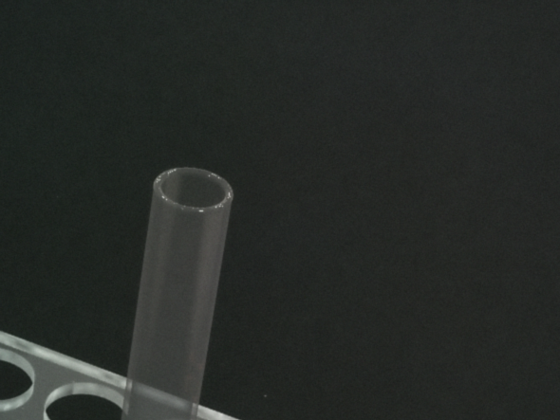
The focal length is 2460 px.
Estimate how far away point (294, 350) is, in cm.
70.2
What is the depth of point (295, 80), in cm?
82.2
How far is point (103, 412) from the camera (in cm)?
66.5
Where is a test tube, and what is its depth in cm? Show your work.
Location: (197, 225)
Edge pixels: (131, 349), (205, 359)
Span in pixels = sqrt((205 - 131)^2 + (359 - 349)^2) = 75 px
Actual span: about 1.5 cm
Distance from the camera = focal length * actual span / span in pixels = 2460 * 1.5 / 75 = 49.2 cm
